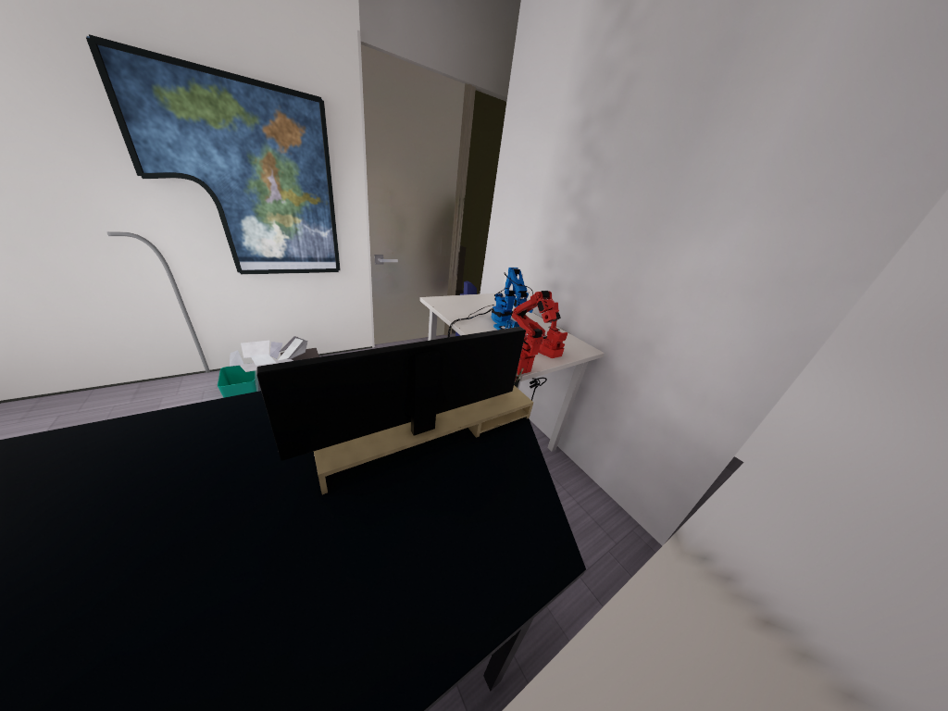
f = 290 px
> What is the longest measurement of the monitor in mm?
610 millimeters
> Estimate the distance between the camera and the monitor. Answer in mm.
619 millimeters
